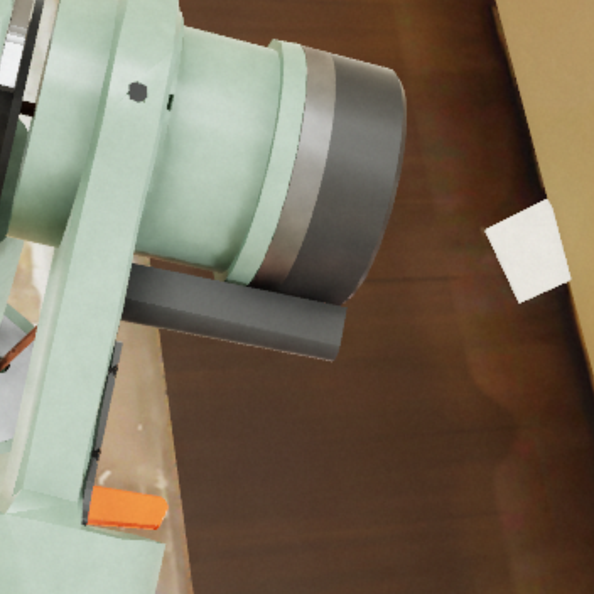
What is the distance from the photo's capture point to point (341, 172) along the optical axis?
278 millimetres

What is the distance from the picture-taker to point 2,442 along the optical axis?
40.1 centimetres

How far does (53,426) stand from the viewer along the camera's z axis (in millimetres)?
261

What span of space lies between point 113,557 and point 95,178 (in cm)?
7.4

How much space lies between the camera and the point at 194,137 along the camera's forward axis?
0.273 m

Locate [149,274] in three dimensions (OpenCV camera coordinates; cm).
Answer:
(-3.2, -0.5, 28.8)

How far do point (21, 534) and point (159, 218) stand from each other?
0.070 meters

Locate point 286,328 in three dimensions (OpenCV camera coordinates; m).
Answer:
(-0.002, 0.007, 0.295)

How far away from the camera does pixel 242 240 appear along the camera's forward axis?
28.4 centimetres

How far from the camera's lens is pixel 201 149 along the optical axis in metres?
0.274

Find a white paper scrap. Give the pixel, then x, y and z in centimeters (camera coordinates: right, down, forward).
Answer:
[537,255], at (29.8, -5.1, 168.0)

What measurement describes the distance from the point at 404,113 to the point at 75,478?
102mm

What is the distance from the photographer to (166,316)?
11.37 inches

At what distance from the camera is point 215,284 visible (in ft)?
0.957
